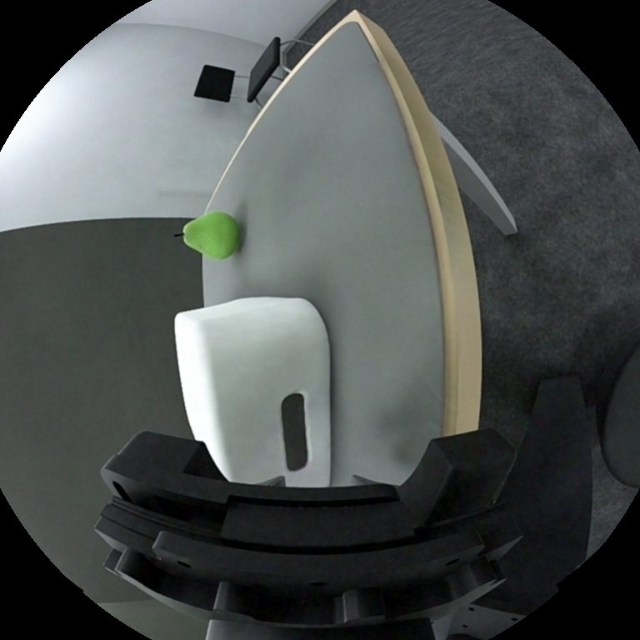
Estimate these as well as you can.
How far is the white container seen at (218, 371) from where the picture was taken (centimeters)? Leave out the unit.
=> 15.0
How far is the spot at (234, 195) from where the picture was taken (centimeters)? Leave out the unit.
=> 36.7
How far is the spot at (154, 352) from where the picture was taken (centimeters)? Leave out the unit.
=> 66.4
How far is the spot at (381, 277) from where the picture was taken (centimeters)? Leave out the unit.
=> 14.7
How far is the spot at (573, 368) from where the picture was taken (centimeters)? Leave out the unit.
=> 47.5
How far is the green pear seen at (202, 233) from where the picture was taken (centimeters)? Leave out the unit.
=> 29.2
